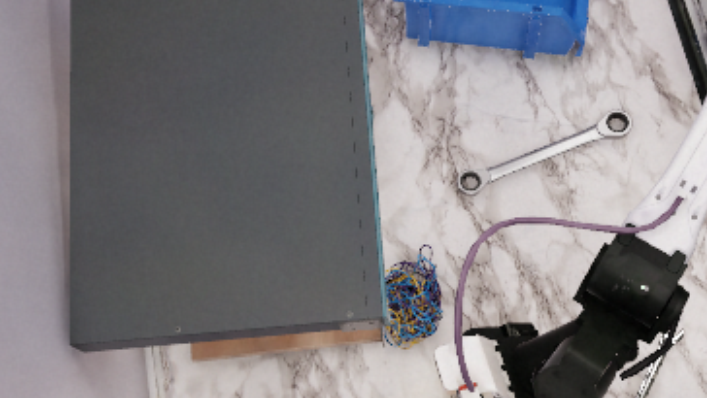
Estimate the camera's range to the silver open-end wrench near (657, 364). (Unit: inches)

Roughly 48.1 inches

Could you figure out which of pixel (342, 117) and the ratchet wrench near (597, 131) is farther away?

The ratchet wrench near (597, 131)

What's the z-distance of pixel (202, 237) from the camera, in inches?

Roughly 39.2 inches

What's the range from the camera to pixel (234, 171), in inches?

Roughly 39.9 inches

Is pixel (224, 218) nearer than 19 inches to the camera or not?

No

